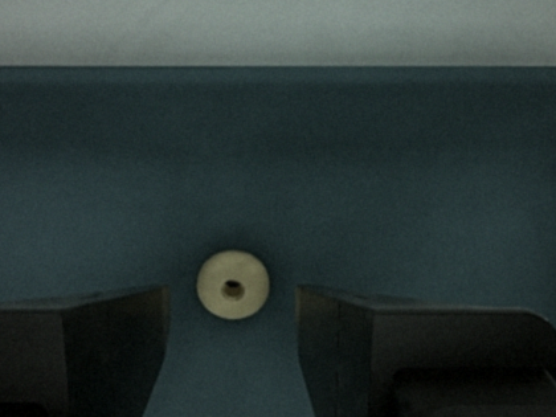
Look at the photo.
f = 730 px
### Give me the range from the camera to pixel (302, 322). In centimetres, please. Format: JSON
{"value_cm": 16.4}

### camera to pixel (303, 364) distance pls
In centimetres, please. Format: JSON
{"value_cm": 16.5}

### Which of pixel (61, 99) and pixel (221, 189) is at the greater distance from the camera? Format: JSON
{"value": "pixel (221, 189)"}

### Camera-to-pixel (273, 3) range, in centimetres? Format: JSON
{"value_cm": 18.1}

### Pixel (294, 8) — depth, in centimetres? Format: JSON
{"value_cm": 18.2}

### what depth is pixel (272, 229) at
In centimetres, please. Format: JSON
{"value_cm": 18.6}

